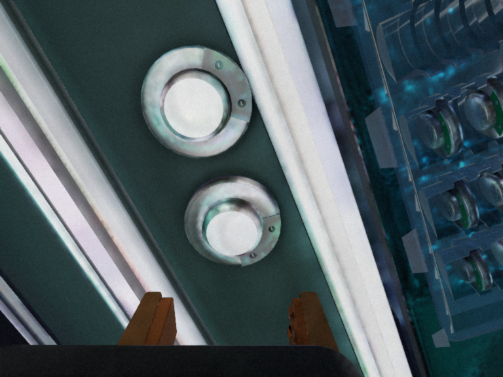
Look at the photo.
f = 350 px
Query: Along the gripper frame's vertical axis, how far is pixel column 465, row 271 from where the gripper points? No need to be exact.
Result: Down: 6 cm
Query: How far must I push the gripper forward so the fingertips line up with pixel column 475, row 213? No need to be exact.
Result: 10 cm
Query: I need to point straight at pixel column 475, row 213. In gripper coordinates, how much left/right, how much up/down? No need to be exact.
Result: Right: 13 cm, down: 2 cm
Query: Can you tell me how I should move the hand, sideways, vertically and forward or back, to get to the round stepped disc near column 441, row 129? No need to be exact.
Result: Right: 10 cm, up: 3 cm, forward: 10 cm
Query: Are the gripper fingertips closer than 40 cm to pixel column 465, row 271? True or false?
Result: True
